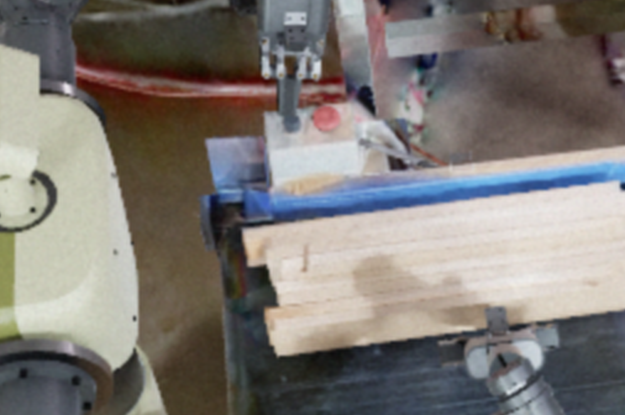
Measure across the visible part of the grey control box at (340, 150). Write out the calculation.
Real span ≈ 20.7 cm
Opposite edges: (269, 159), (409, 143)
Span in the image = √((409 − 269)² + (159 − 143)²) = 141 px
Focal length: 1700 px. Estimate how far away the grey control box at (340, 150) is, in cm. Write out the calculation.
Distance = focal length × real span / span in the image = 1700 × 20.7 / 141 = 249.6 cm
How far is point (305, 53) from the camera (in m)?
2.280
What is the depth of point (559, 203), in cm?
238.1
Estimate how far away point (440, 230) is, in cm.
235.2
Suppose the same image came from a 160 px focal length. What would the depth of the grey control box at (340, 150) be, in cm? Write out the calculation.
Distance = focal length × real span / span in the image = 160 × 20.7 / 141 = 23.5 cm
